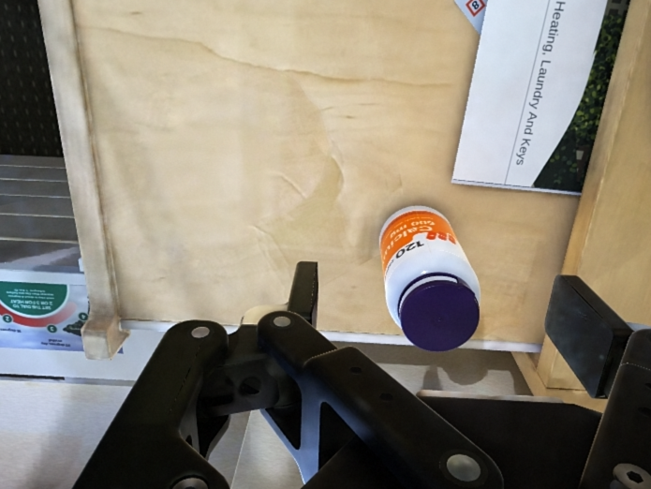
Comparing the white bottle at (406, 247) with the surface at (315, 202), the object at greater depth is the surface at (315, 202).
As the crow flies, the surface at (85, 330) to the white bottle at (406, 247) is 9.5 inches.
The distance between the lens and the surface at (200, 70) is 11.7 inches.
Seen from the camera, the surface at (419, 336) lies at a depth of 9.5 inches.
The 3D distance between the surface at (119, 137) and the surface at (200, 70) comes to 2.8 inches.
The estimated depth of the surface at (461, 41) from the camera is 11.2 inches.
